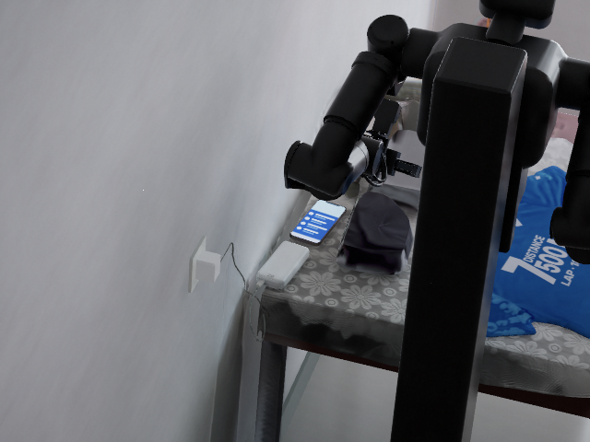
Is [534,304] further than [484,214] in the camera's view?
Yes

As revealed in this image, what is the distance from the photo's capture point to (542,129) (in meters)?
4.126

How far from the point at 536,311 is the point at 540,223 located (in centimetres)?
34.3

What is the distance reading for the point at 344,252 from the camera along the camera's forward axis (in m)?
4.723

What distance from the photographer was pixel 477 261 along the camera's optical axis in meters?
4.103

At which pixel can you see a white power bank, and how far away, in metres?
[283, 271], 4.681 metres

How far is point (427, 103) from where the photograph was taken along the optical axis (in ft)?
13.634

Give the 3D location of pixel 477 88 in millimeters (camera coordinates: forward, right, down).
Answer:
(3891, 337, -244)

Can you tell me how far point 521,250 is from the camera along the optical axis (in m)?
4.844

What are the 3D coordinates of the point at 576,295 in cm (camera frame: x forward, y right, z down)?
(471.5, 62.8, 16.6)

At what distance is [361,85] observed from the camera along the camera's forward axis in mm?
4188

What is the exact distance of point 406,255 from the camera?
4.739 metres

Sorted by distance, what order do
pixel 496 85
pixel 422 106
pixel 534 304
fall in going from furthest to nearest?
pixel 534 304, pixel 422 106, pixel 496 85

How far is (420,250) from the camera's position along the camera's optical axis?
13.533 feet

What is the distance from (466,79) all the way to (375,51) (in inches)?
14.67

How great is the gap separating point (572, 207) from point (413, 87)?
1.216 metres

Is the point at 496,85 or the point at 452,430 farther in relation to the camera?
the point at 452,430

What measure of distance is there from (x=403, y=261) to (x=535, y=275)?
0.997 feet

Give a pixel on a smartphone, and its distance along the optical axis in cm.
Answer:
(312, 226), 485.4 cm
